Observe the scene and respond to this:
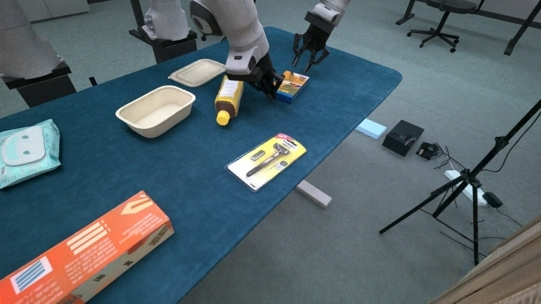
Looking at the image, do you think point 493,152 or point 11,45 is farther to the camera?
point 493,152

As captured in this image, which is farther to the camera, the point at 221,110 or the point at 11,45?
the point at 11,45

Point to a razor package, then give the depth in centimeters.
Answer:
[267,163], 60.0 centimeters

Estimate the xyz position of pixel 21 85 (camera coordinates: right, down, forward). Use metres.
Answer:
(-0.771, -0.206, 0.798)

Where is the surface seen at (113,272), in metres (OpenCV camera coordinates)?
(-0.248, 0.190, 0.406)

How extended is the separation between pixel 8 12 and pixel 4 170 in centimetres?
48.9

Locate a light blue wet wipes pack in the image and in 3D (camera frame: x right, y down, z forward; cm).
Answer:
(17, 152), at (-54.3, 0.2, 55.1)

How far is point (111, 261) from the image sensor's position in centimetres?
39.2

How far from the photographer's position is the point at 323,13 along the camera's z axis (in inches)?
29.55

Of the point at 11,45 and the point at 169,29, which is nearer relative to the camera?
the point at 11,45

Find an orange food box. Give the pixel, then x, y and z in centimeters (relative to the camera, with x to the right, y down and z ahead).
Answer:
(96, 248), at (-27.3, 15.2, 40.4)

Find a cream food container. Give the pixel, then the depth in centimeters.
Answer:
(146, 113), 71.6 centimeters

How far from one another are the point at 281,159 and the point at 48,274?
460 mm

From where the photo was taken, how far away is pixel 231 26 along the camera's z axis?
1.809 feet

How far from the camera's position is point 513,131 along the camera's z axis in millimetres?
901

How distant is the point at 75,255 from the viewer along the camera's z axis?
15.52 inches

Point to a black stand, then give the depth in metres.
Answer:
(501,141), 0.940 metres

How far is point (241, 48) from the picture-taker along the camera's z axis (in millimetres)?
595

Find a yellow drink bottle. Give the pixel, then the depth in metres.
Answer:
(226, 93), 0.719 metres

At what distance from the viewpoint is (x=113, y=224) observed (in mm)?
435

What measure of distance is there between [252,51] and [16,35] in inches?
27.92

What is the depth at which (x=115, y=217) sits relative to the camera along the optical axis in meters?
0.44

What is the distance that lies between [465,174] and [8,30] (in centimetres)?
165.7
